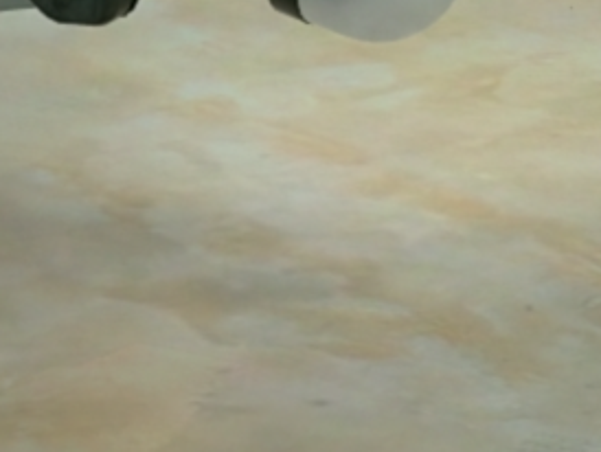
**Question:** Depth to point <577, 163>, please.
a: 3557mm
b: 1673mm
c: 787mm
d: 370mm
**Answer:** c: 787mm

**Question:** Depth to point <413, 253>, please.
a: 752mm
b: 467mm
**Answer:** a: 752mm

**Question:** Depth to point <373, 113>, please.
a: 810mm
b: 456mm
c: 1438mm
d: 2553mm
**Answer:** a: 810mm

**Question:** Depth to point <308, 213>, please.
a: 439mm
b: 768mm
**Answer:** b: 768mm

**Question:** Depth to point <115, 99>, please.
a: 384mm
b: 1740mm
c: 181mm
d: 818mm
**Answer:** d: 818mm

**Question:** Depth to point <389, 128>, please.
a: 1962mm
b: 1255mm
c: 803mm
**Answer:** c: 803mm

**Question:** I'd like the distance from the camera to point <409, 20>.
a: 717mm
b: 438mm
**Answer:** a: 717mm

